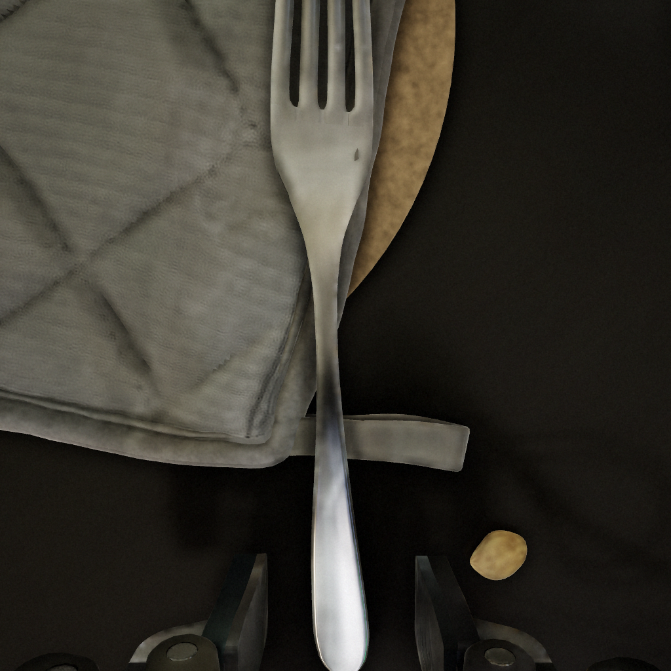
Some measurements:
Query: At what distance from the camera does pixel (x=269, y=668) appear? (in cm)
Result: Approx. 17.2 cm
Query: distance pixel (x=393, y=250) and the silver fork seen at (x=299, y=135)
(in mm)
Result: Approx. 37 mm
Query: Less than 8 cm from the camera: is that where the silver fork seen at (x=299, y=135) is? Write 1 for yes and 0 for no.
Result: 0
